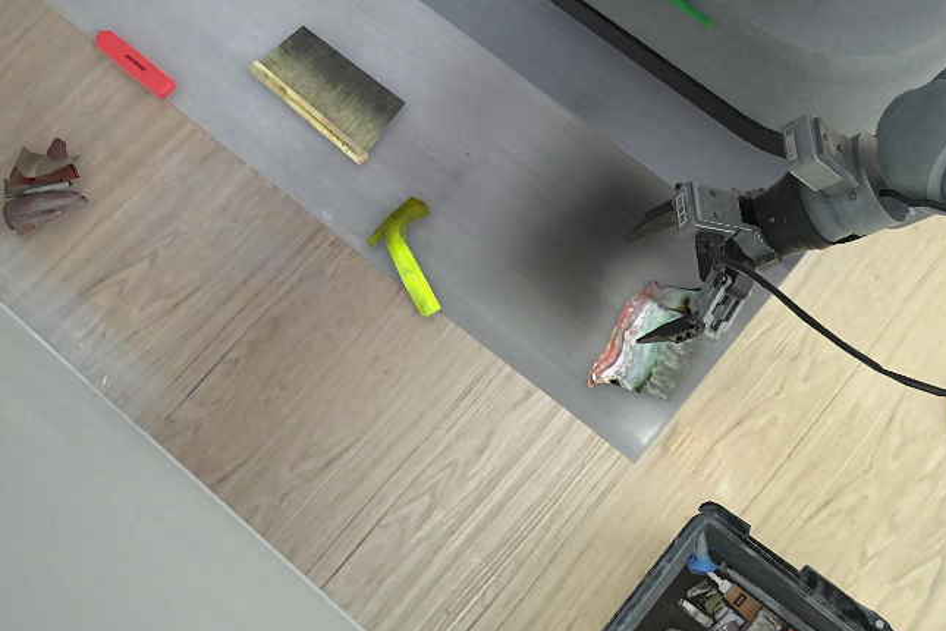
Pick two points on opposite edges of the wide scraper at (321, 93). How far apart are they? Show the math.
True size ≈ 9.5 cm
Edges: (303, 117), (348, 60)
Size in the image = √((348 − 303)² + (117 − 60)²) = 73 px
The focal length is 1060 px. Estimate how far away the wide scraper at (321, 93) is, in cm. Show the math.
Distance from the camera = focal length × true size / size in the image = 1060 × 9.5 / 73 = 137.9 cm
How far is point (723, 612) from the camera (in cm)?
111.7
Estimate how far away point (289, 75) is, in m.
1.347
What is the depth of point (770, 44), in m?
1.059
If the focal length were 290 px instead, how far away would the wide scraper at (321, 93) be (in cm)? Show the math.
Distance from the camera = focal length × true size / size in the image = 290 × 9.5 / 73 = 37.7 cm
